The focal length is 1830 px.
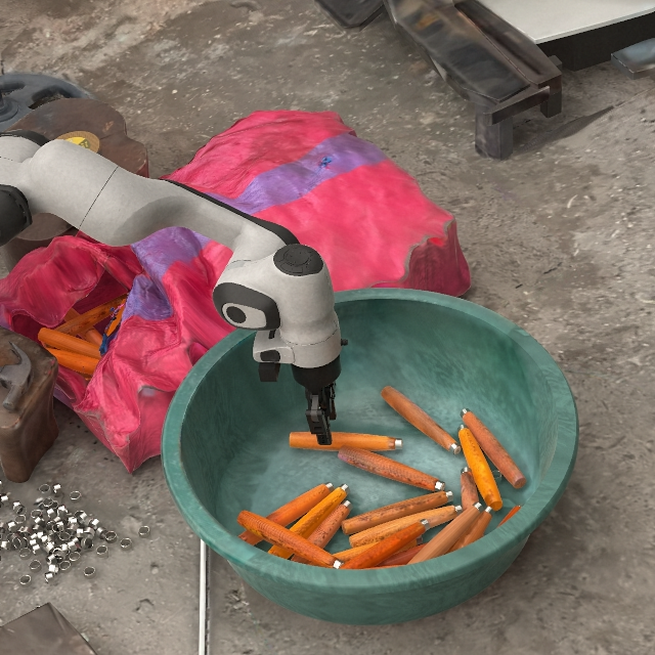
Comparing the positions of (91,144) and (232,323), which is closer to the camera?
(232,323)

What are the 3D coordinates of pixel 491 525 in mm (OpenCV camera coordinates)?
(245, 296, 2726)

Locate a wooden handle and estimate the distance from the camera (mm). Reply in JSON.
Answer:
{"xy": [282, 535], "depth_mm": 2663}

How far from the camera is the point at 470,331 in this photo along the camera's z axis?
284.6 cm

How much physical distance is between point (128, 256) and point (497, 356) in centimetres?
65.7

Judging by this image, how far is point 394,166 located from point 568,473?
766mm

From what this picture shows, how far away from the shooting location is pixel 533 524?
2510 millimetres

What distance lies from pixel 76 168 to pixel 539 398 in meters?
0.769

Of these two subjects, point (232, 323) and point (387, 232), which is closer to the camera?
point (232, 323)

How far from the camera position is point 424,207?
10.038 feet

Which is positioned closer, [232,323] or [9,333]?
[232,323]

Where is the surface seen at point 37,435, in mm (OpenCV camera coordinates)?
(-459, 171, 2888)

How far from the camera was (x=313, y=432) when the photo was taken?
2769mm

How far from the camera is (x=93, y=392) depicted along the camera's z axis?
2.855 meters

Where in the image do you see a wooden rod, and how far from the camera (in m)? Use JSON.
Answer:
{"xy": [447, 534], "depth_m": 2.630}

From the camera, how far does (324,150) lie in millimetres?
3110

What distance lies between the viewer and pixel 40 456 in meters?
2.908

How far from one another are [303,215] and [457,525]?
0.624 meters

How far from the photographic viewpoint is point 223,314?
2.676m
